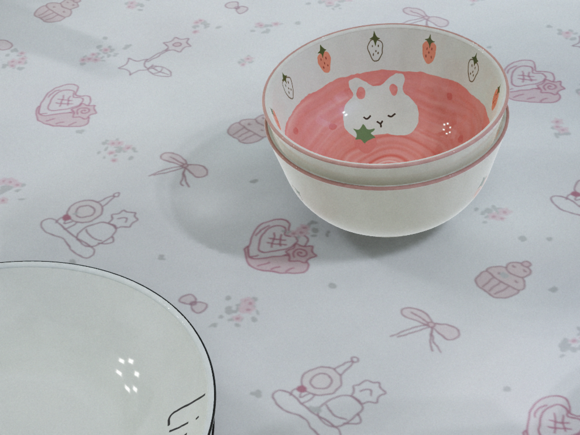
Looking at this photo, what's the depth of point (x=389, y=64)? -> 86.8 centimetres.
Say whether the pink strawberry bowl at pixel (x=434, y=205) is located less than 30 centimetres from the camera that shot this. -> No.
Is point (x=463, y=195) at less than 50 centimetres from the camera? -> No.
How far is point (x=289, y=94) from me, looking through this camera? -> 84.5 centimetres.
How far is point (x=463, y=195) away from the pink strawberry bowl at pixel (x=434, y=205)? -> 1.8 centimetres.
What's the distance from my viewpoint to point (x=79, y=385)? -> 73.6 centimetres.
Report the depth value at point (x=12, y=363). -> 75.1 centimetres.
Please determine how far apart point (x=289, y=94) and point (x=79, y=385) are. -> 20.3 centimetres.
